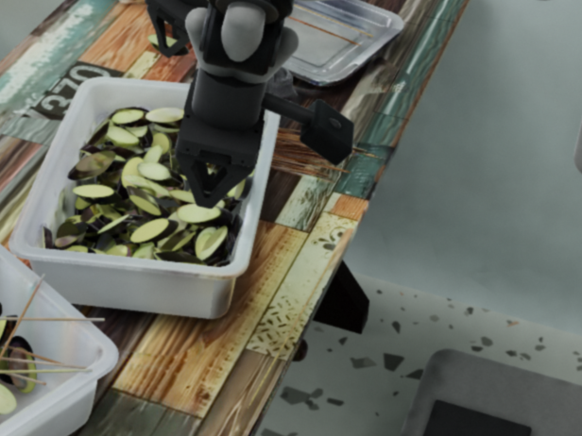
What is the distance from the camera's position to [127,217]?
4.076 feet

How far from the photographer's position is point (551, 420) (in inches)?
70.49

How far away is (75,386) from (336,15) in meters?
0.817

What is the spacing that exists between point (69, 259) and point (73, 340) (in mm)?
94

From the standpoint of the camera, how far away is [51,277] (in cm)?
119.8

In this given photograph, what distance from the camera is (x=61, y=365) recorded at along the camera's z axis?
1086 millimetres

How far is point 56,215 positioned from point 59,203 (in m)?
0.016

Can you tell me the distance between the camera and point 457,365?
6.127ft

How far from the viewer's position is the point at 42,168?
1259 millimetres

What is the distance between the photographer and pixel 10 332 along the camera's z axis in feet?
3.637

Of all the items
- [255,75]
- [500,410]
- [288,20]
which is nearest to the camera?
[255,75]

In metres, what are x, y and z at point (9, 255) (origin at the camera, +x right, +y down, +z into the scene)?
(-0.277, 0.037, 1.152)

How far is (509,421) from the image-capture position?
1778 millimetres

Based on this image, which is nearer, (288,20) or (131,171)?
(131,171)

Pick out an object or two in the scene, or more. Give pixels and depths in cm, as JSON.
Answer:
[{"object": "eggplant slice", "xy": [148, 235], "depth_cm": 122.1}]

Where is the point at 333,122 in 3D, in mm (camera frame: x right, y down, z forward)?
(35, -79, 966)

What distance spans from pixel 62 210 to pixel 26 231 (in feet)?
0.362
